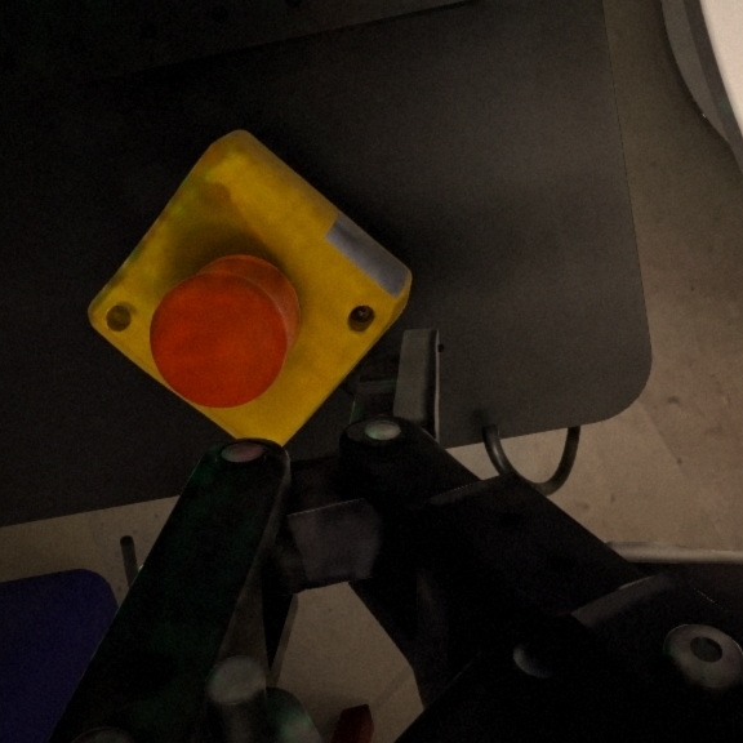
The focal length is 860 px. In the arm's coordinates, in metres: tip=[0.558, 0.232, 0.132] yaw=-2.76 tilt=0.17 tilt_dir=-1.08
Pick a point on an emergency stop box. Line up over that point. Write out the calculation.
Emergency stop box: at (292, 297)
Spot straight below the gripper: (542, 249)
Offset right in the picture ≈ -0.080 m
Offset up in the picture ≈ -0.006 m
Picture right, in the arm's axes = (cos(yaw), sin(yaw)) = (cos(-2.76), sin(-2.76)) = (-0.928, -0.372)
Picture up, in the arm's axes = (-sin(yaw), cos(yaw)) = (0.372, -0.928)
Move = offset right · picture right + offset up · picture up = -0.080 · (-0.928, -0.372) + (-0.006) · (0.372, -0.928) = (0.072, 0.035) m
Target = tip + move = (0.558, 0.232) + (0.072, 0.035) = (0.630, 0.267) m
Length of the move = √(0.072² + 0.035²) = 0.080 m
Lined up already (within 0.02 m)? 0.080 ≥ 0.02, so no
